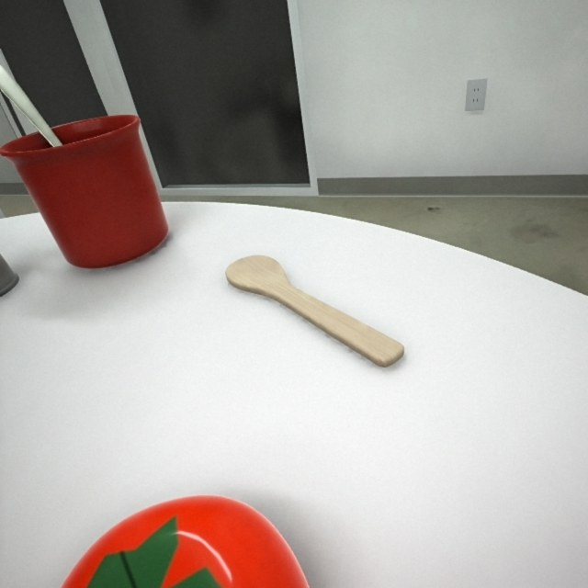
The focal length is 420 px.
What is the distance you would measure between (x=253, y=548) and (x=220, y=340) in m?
0.127

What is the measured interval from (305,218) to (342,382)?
0.550 feet

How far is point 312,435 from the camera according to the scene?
0.152 metres

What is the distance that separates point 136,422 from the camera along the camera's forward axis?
0.557 feet

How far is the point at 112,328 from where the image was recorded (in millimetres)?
228

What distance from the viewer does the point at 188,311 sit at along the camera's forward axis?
0.755 feet

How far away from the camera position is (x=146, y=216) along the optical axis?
28.5cm

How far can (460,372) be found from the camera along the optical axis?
16.6cm

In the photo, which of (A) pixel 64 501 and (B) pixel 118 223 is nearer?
(A) pixel 64 501

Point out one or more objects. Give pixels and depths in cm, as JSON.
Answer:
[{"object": "red mug", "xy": [94, 220], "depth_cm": 26.4}, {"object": "thin utensil", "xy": [5, 87], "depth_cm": 28.7}, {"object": "wooden spoon", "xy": [270, 277], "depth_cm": 24.0}]

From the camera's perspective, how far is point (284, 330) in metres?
0.205

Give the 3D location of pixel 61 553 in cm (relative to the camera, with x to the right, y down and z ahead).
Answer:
(-7.3, 8.1, 13.0)

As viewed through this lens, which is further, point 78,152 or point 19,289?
point 19,289

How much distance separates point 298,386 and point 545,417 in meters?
0.090

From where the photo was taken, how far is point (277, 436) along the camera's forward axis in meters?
0.154

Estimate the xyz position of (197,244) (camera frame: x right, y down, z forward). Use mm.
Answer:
(-70, -35, 299)

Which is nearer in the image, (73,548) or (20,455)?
(73,548)

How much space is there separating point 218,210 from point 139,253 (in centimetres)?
8.5
